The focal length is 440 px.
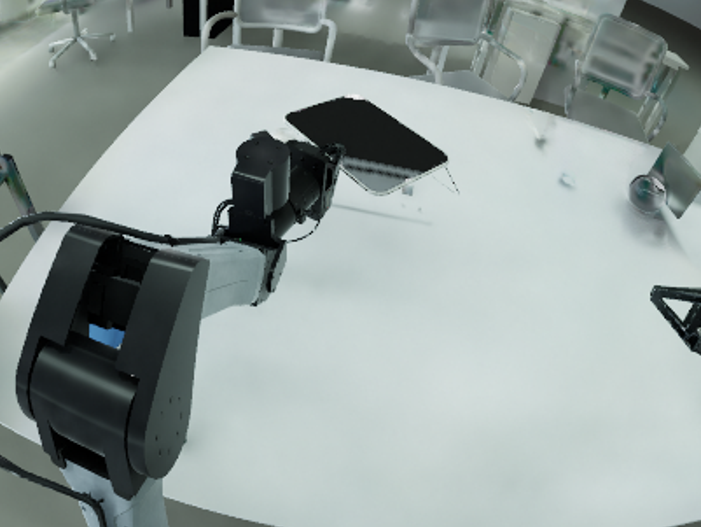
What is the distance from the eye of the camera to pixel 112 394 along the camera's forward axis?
19.4 cm

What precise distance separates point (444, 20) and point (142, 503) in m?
2.003

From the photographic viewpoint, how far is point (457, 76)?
1907mm

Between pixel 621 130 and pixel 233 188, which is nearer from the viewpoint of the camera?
pixel 233 188

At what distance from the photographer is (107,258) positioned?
9.73 inches

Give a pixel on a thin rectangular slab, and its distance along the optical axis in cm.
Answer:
(357, 121), 66.6 cm

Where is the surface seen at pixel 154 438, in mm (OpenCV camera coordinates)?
(-103, 89, 199)

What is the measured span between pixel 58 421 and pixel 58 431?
0.042ft

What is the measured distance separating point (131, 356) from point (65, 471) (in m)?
0.105

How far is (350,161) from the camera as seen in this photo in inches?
23.42

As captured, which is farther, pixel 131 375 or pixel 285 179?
pixel 285 179

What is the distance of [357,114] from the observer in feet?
2.230

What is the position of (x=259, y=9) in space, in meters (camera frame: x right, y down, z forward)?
(-0.465, -1.146, 1.766)

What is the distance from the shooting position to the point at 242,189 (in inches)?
16.50

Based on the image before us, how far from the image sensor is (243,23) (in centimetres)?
179.4

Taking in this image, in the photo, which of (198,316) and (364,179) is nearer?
(198,316)

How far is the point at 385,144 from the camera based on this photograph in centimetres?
63.3

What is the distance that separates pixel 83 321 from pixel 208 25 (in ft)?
5.612
